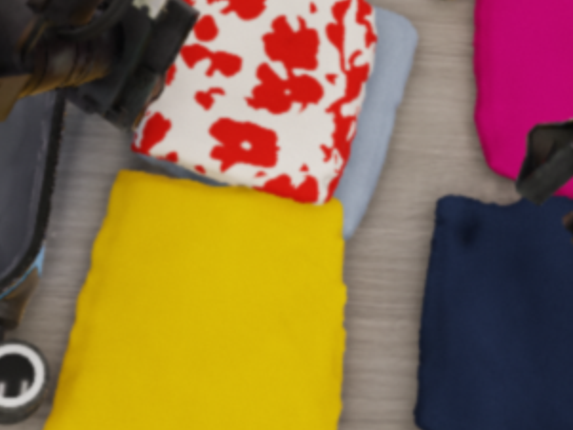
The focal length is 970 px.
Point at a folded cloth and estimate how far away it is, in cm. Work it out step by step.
Position in the image: (246, 394)
Edge pixels: (72, 328), (342, 364)
Apparent size = sqrt((342 - 72)^2 + (364 - 328)^2) = 272 px
Physical size ≈ 21.8 cm
Depth = focal length * physical size / apparent size = 970 * 21.8 / 272 = 77.7 cm
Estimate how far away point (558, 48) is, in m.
0.963
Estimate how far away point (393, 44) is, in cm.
94.1
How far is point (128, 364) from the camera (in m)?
0.752
